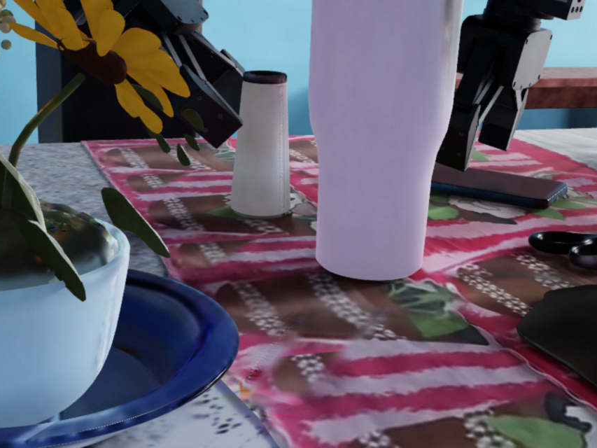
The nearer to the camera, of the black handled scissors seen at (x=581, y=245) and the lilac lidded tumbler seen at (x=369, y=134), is the lilac lidded tumbler.
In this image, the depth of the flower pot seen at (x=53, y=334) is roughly 0.35 metres.
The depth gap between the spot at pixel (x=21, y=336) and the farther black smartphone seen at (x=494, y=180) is 0.48 metres.
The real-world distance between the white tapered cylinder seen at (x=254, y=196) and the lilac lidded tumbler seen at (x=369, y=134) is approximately 0.17 metres.
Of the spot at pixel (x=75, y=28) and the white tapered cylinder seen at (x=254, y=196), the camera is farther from the white tapered cylinder seen at (x=254, y=196).
